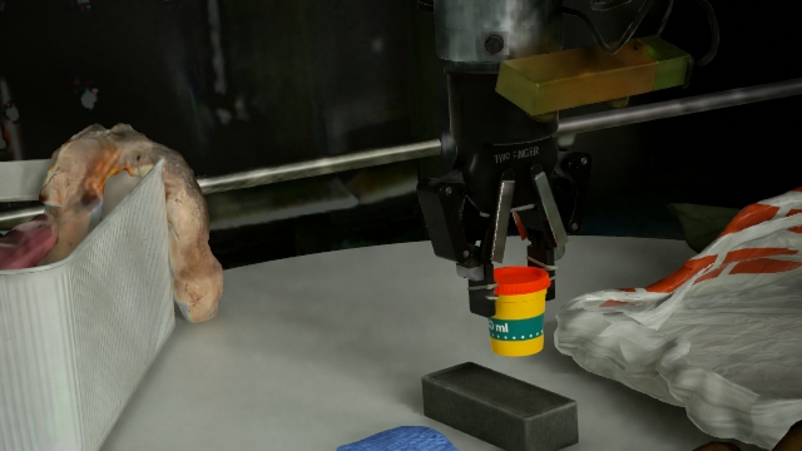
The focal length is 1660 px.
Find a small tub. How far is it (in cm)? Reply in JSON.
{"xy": [505, 330], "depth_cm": 116.3}
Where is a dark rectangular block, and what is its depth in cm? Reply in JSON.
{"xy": [488, 402], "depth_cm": 117.3}
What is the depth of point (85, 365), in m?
1.179
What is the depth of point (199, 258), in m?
1.493
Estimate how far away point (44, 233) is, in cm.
142.9
